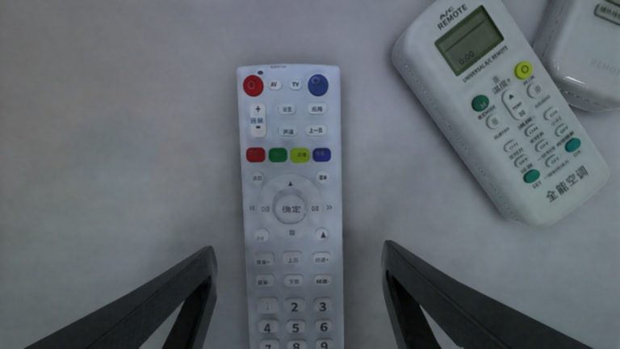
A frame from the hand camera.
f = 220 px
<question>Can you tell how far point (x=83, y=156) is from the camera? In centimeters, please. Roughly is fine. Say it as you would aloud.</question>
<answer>Twelve centimetres</answer>
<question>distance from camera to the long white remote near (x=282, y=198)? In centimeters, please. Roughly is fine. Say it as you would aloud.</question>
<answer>Eleven centimetres</answer>
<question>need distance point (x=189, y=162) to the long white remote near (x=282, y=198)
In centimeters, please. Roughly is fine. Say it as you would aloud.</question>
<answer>Six centimetres</answer>
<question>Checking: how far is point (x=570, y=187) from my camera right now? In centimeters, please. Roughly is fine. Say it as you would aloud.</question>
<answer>Eleven centimetres</answer>
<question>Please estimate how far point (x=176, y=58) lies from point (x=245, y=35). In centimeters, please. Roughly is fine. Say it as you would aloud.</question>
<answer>Four centimetres</answer>
